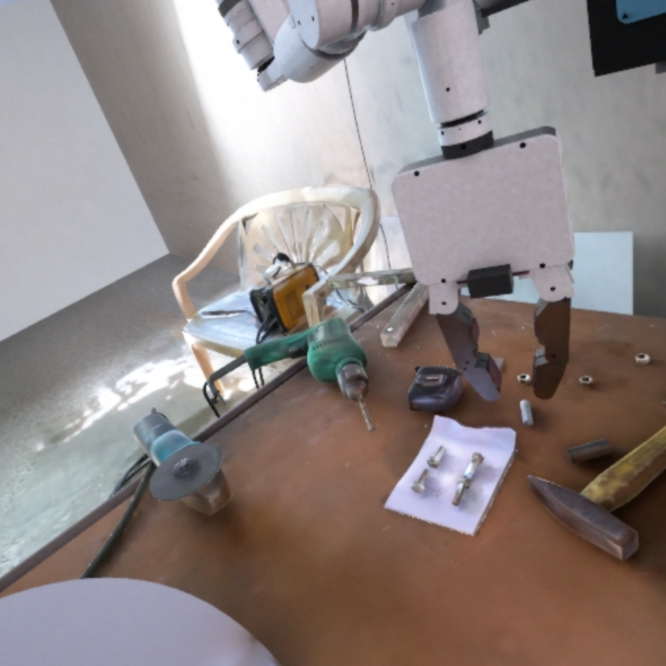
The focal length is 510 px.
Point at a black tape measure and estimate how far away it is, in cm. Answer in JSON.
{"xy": [434, 393], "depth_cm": 67.2}
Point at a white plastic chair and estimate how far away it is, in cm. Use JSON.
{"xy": [222, 326], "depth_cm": 215.5}
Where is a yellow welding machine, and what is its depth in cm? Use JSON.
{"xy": [281, 296], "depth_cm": 179.6}
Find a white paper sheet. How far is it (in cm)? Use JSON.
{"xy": [435, 485], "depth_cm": 57.3}
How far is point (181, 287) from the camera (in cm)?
237.1
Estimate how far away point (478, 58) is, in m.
0.44
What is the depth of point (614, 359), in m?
0.65
